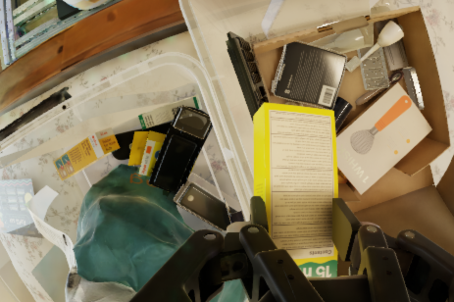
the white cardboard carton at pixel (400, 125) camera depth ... 18 in
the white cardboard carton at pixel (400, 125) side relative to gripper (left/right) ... Right
